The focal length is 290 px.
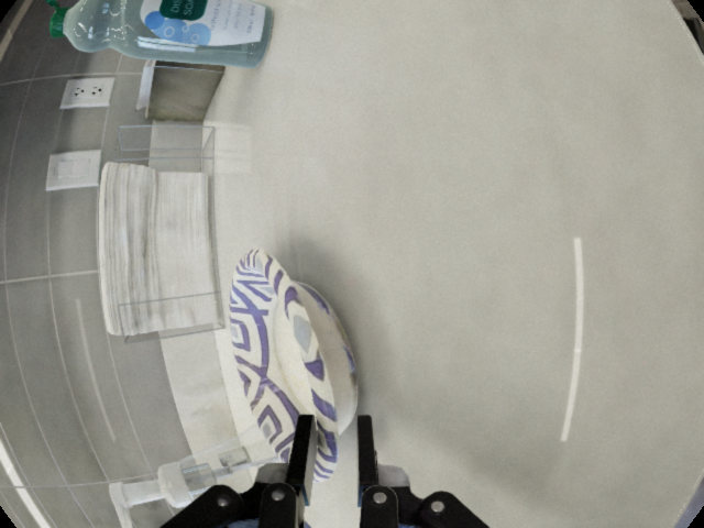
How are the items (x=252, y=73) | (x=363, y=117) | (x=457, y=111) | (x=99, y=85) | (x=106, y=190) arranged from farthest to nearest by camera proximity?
(x=99, y=85), (x=106, y=190), (x=252, y=73), (x=363, y=117), (x=457, y=111)

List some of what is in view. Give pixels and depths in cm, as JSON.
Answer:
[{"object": "patterned paper bowl", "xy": [297, 380], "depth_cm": 21.0}]

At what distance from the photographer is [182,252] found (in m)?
0.380

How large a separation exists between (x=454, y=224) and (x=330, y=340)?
0.267ft

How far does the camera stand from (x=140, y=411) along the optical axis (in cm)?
39.3

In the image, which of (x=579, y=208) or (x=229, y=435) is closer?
(x=579, y=208)

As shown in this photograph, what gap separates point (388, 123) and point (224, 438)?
0.600m

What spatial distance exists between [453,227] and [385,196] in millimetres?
37

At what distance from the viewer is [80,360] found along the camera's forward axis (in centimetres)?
33.6

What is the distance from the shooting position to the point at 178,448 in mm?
426

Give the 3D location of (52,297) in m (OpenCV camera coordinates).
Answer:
(-0.511, 0.057, 0.312)

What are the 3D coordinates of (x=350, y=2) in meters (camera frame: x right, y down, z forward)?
(-0.001, -0.155, 0.126)

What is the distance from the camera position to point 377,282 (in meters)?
0.133

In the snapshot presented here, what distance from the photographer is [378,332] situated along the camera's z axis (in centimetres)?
13.6

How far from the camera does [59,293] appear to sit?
323 millimetres

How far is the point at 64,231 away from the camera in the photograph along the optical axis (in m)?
0.332

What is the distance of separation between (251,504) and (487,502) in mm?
96
